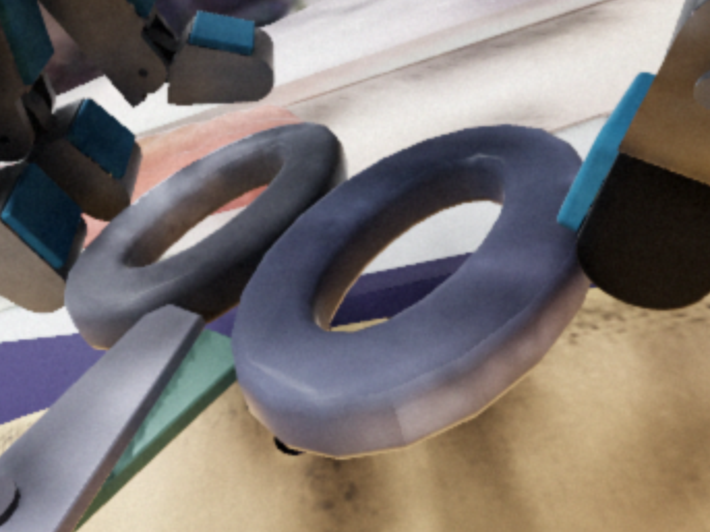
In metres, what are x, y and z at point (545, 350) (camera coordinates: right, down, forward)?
(0.022, 0.010, 0.106)

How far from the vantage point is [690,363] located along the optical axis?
0.552 ft

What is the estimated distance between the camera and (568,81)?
301 mm

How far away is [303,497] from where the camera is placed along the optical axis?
155 mm

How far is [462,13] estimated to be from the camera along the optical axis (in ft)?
1.379

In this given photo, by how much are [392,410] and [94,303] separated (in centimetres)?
6.2

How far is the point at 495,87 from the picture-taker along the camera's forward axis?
0.315 metres

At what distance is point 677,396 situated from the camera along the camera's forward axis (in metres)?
0.162

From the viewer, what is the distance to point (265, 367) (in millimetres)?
99

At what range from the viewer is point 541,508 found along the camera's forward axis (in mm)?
147

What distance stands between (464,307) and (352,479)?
6.9cm

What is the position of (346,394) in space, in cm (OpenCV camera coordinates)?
(-0.4, 1.6, 9.4)

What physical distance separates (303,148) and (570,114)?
15.0cm

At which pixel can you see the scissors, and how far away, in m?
(294,232), 0.128 m
